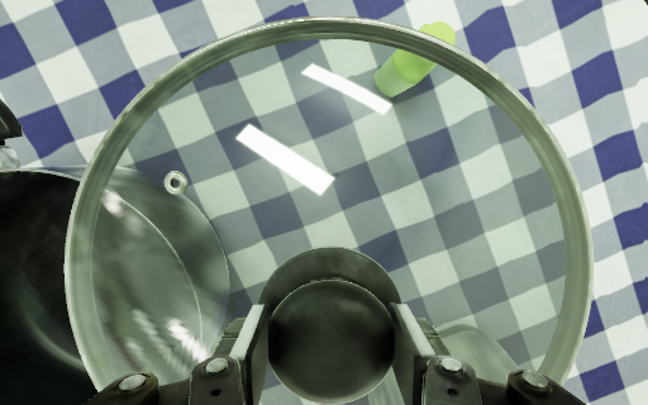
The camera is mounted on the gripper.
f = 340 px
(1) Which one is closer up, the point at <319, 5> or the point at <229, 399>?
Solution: The point at <229, 399>
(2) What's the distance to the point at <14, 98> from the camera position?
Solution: About 332 mm
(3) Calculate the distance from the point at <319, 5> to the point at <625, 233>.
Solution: About 394 mm
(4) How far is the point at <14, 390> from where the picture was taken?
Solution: About 320 mm
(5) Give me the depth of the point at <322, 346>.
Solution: About 111 mm
